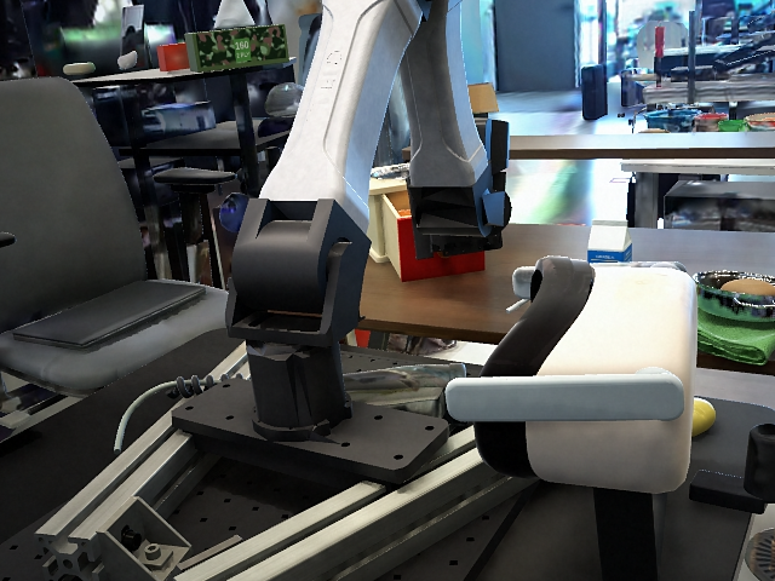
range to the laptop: 1759 mm
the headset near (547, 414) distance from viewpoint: 418 mm
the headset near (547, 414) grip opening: 107 mm
